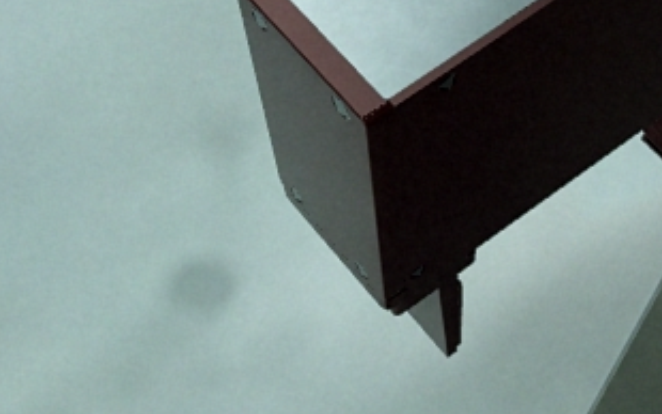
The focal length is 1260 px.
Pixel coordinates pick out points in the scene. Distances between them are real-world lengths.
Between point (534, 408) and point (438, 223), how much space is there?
36.1 cm

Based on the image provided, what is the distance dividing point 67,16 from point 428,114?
22.38 inches

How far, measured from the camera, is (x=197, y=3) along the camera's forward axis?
76.8cm

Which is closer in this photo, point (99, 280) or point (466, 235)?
point (466, 235)

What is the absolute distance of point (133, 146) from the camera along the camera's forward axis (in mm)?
720

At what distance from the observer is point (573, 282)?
2.142 ft

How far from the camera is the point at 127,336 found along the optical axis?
25.96 inches

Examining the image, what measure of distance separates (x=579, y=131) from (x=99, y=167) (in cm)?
46.1

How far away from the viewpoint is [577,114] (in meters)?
0.286

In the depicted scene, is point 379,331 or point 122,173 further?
point 122,173

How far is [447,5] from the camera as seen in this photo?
0.791 feet

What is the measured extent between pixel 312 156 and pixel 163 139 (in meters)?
0.456

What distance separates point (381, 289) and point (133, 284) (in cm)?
40.2

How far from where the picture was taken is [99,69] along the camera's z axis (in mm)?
749

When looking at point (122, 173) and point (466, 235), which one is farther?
point (122, 173)

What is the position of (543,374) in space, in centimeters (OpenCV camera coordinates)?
(10.7, 8.4, 62.9)

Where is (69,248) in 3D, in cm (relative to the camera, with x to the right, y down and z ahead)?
(-14.3, 2.3, 68.9)

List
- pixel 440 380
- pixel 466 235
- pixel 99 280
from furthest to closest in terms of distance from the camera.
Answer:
pixel 99 280 > pixel 440 380 > pixel 466 235

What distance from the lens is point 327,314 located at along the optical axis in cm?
65.6

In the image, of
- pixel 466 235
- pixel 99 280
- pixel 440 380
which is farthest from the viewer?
pixel 99 280

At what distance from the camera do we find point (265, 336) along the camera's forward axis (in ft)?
2.141

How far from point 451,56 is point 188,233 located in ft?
1.526

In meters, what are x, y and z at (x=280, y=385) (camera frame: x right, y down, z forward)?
(-0.026, 0.091, 0.638)
